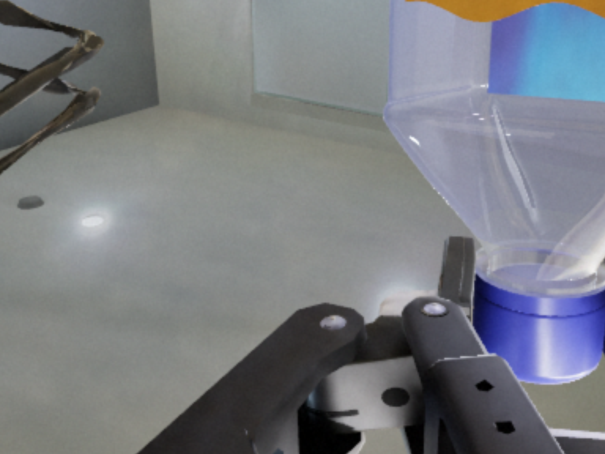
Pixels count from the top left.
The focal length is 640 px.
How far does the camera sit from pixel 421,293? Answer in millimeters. 137 mm
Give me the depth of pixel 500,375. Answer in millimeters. 91 mm
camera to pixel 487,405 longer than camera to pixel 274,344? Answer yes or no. no
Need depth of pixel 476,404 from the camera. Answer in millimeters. 86 mm
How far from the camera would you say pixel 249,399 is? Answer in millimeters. 98 mm
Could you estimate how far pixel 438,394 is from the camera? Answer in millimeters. 94 mm
